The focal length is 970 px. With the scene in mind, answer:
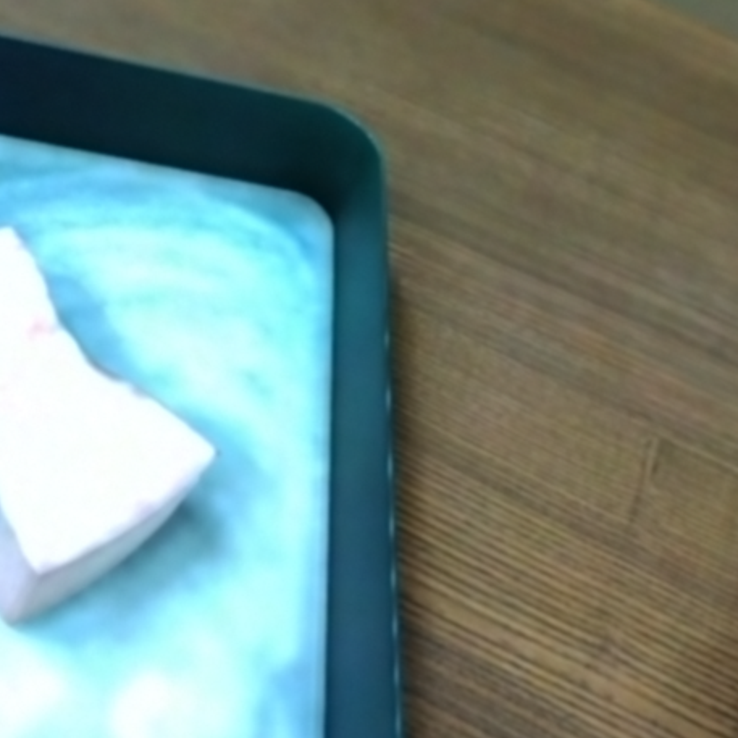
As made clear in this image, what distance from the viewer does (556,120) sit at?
0.419 metres

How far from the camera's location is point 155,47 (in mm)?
374

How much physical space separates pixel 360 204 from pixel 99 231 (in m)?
0.084

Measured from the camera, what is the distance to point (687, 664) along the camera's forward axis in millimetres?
284

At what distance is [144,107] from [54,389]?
11.4cm

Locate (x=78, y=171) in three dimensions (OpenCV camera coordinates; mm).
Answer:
(-96, -66, 314)

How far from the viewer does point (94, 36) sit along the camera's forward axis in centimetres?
36.8

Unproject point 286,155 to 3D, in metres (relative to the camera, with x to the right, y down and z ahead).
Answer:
(-0.028, -0.073, 0.323)

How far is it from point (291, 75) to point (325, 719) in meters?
0.253

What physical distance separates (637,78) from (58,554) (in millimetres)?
360

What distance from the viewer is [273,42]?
15.60 inches

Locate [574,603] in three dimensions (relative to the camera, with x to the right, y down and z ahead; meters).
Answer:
(0.058, 0.065, 0.285)

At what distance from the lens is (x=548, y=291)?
355 millimetres

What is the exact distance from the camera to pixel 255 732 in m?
0.233

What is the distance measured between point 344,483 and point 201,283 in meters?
0.084

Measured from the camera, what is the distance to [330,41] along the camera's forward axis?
1.338 ft

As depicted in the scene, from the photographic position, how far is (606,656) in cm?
27.9

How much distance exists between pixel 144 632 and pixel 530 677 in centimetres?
10.2
